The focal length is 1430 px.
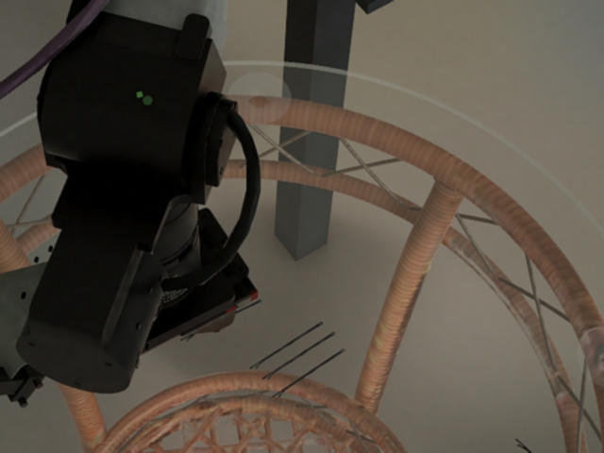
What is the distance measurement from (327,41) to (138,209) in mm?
604

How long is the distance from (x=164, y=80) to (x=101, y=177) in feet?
0.230

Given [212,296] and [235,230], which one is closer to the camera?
[235,230]

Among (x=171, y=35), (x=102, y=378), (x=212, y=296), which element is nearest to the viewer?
(x=171, y=35)

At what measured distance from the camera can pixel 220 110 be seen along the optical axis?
2.101ft

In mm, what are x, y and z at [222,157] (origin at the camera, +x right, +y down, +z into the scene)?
(-36, -32, 651)

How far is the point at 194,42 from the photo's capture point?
63.0 cm

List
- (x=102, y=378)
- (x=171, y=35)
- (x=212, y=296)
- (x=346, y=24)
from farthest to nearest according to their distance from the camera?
(x=346, y=24), (x=212, y=296), (x=102, y=378), (x=171, y=35)

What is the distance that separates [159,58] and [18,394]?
0.232 m

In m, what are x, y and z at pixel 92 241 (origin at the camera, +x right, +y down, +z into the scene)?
(-0.097, 0.007, 0.657)

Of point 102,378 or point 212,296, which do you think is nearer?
point 102,378

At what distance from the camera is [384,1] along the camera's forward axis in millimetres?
1076

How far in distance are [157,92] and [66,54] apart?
4.5 centimetres

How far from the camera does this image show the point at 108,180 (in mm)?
674

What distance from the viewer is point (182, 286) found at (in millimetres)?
670

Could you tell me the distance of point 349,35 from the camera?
49.56 inches

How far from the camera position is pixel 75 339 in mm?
646

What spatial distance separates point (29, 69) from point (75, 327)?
0.116 m

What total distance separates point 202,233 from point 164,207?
0.469ft

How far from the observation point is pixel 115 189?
67.2 centimetres

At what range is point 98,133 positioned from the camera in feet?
2.080

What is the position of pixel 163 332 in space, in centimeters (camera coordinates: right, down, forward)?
(-7.5, 5.7, 77.2)
